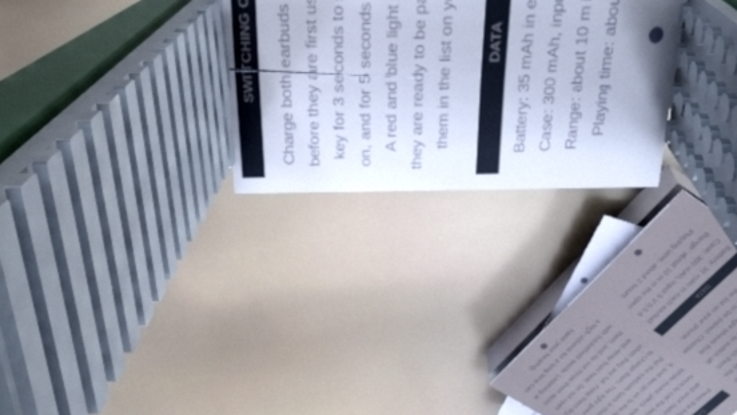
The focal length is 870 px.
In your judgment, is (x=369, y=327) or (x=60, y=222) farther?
(x=369, y=327)

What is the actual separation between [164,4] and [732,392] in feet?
0.69

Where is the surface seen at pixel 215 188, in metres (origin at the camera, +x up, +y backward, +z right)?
(0.002, -0.107, -0.019)

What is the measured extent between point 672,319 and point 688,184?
0.04 meters

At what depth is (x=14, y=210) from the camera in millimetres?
57

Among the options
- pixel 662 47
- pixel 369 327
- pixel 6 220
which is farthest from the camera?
pixel 369 327

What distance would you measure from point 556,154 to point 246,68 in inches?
1.68

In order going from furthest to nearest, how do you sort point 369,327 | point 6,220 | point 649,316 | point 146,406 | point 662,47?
1. point 146,406
2. point 369,327
3. point 649,316
4. point 662,47
5. point 6,220

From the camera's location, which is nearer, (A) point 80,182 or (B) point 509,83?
(A) point 80,182

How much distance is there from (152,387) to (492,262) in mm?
117

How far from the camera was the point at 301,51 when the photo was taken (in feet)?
0.37

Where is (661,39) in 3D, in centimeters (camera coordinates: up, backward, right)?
(2.1, -10.9, 3.7)

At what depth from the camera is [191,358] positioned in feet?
0.90

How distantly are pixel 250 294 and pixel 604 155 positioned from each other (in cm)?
16.3

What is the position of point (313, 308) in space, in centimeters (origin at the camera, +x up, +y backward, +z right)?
(-3.1, -26.3, -1.7)

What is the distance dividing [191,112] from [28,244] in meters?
0.04

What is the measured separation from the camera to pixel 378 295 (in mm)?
259

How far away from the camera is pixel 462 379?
273 mm

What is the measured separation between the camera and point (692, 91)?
4.16 inches

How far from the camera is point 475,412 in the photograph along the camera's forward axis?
28.0 centimetres

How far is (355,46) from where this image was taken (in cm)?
11.2

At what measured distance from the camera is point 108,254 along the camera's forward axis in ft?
0.24

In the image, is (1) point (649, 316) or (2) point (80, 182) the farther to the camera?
(1) point (649, 316)
